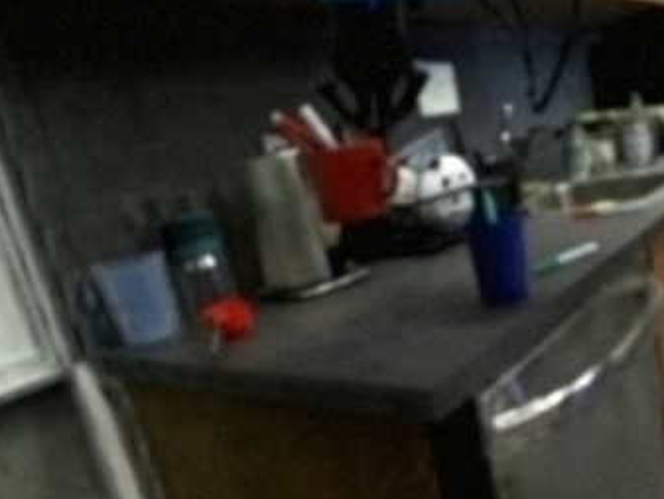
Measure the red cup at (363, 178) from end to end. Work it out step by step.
Real size ≈ 10.1 cm
Edge pixels: (311, 192), (399, 170)
Apparent size = √((399 − 311)² + (192 − 170)²) = 91 px
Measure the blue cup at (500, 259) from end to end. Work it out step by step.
Real size ≈ 10.1 cm
Edge pixels: (493, 221), (509, 303)
Apparent size = √((509 − 493)² + (303 − 221)²) = 84 px
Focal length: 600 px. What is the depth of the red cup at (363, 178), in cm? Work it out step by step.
Depth = focal length × real size / apparent size = 600 × 10.1 / 91 = 66.6 cm
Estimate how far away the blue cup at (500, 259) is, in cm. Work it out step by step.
Depth = focal length × real size / apparent size = 600 × 10.1 / 84 = 72.1 cm
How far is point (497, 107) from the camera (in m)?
1.843
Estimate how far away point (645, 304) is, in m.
1.092
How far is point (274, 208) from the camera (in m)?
0.971
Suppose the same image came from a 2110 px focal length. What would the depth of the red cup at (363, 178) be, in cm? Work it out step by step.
Depth = focal length × real size / apparent size = 2110 × 10.1 / 91 = 234.2 cm
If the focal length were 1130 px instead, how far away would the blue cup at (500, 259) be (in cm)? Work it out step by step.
Depth = focal length × real size / apparent size = 1130 × 10.1 / 84 = 135.9 cm
